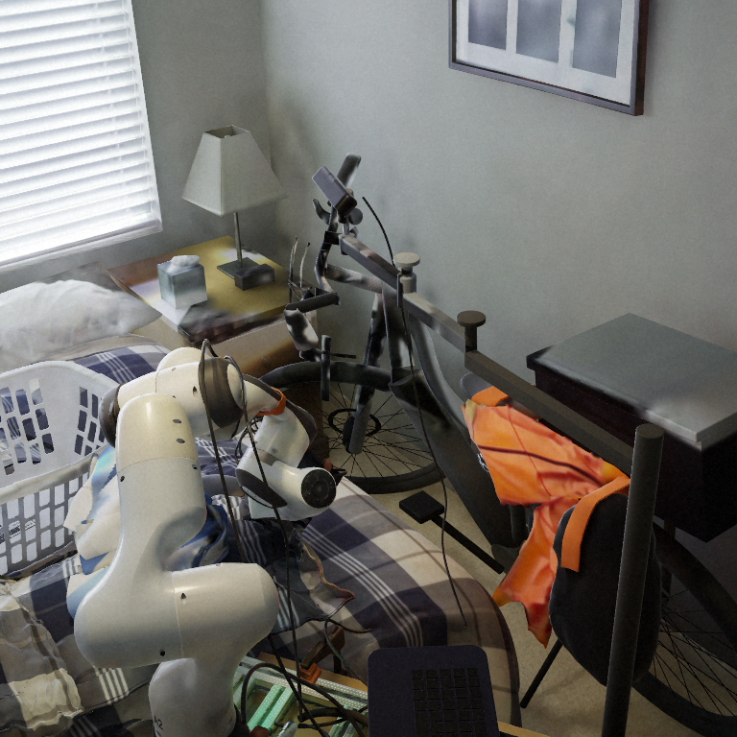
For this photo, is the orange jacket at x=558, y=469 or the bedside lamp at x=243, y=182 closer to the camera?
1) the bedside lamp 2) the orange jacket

2) the orange jacket

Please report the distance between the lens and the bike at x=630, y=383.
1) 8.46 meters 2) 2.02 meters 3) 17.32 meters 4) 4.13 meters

2) 2.02 meters

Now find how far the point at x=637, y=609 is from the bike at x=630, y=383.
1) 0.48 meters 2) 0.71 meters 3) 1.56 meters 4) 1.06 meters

2) 0.71 meters

